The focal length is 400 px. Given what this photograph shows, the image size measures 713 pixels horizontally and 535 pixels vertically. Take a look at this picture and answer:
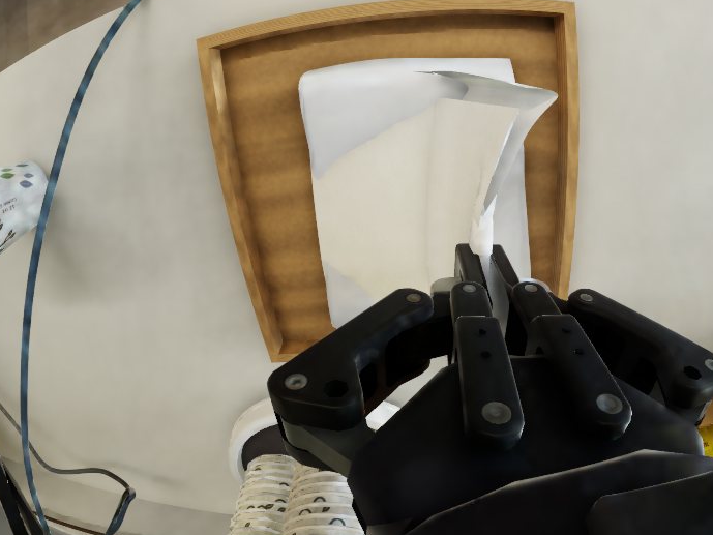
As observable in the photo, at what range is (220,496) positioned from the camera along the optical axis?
45.6cm

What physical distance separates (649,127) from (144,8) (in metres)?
0.376

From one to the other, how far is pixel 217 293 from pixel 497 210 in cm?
22.4

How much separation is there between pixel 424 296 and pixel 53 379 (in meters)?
0.511

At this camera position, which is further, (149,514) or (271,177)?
(149,514)

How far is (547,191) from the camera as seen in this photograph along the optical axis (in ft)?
0.805

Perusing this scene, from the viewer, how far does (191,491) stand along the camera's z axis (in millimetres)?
460

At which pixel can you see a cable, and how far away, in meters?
[38, 241], 0.193 meters

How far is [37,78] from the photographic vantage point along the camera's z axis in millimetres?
240

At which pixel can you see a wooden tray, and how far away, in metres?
(248, 32), 0.204 metres

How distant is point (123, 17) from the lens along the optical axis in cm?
20.0

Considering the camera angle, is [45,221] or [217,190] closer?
[45,221]

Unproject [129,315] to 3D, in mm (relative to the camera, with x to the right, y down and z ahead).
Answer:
(-215, 42, 332)

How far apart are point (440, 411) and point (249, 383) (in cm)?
30.5

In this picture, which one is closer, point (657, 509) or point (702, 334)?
point (657, 509)

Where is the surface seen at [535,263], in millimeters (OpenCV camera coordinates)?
(130, -4, 269)

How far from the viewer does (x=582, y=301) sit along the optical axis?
0.112m

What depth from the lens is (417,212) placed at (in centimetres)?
23.2

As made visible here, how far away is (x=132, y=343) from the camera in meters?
0.347
